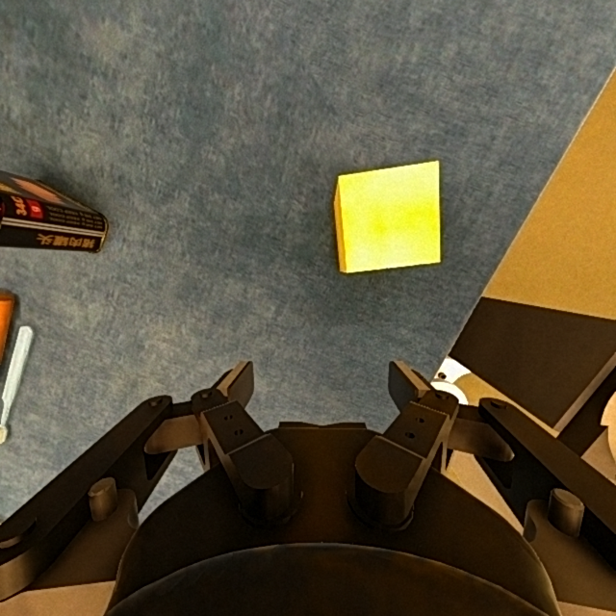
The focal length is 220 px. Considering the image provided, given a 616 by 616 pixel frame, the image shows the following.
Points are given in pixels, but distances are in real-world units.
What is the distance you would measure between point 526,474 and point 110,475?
0.118 m

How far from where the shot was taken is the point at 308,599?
0.059 ft

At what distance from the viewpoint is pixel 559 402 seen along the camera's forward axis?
10.38 inches

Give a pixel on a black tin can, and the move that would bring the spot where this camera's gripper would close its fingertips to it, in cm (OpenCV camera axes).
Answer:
(82, 229), offset (-23.5, -12.1, 7.8)

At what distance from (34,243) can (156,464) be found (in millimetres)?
242

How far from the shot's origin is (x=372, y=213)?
0.164 m

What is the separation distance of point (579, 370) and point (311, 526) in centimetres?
38.1

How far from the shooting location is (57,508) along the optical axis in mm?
50

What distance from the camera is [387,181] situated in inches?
6.30

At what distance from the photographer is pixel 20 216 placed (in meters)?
0.179

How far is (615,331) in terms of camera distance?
0.247 m

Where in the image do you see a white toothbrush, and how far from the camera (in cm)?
(11, 396), 29.1 cm

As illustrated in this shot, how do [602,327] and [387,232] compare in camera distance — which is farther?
[602,327]

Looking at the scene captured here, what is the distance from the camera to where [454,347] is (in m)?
0.467

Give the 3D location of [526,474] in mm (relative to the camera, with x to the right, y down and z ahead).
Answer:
(64, 48, 65)

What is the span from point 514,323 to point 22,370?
0.706 meters

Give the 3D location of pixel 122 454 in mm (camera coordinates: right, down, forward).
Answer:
(-54, 43, 66)

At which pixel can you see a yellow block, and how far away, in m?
(387, 209), 0.163 m

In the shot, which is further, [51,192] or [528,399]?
[528,399]

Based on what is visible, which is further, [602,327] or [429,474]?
[602,327]
